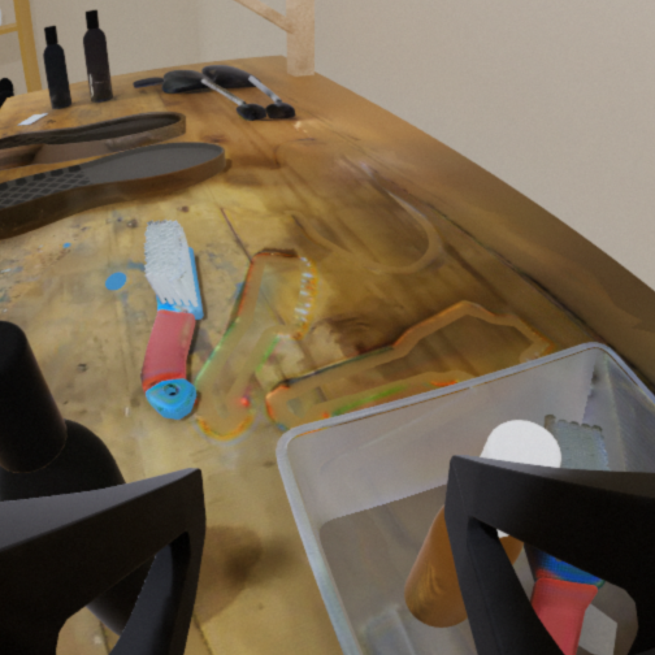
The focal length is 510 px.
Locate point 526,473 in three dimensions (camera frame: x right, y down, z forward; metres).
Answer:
(0.027, 0.020, 0.063)

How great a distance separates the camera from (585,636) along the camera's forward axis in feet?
0.56

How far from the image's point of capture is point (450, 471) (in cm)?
9.6

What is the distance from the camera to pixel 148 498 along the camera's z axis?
64 mm

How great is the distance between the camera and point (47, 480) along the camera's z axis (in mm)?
106

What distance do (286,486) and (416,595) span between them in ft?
0.22

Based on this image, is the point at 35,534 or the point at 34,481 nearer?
the point at 35,534

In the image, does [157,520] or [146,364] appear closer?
[157,520]

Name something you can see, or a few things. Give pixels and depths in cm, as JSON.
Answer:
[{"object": "dark bottle", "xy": [91, 56], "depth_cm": 69.5}, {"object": "black shoe tree", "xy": [195, 79], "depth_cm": 78.3}]

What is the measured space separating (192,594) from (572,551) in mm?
65

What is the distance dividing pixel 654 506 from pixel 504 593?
46 mm

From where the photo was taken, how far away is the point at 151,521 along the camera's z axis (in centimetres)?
6.4

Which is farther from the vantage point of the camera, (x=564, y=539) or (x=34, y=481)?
(x=34, y=481)

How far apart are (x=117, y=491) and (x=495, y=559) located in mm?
62

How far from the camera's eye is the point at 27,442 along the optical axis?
0.321 ft

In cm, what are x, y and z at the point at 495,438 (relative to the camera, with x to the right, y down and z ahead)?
(4.4, 2.9, 12.6)

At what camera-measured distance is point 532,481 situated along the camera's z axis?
61 mm

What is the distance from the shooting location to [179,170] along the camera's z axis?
463 mm
